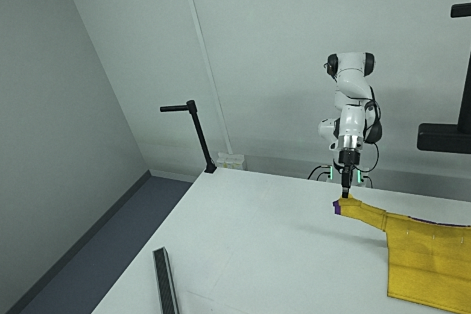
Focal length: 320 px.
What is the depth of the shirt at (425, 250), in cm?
110.3
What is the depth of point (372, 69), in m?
1.474
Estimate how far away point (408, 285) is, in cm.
115.5
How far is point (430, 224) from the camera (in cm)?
110.4
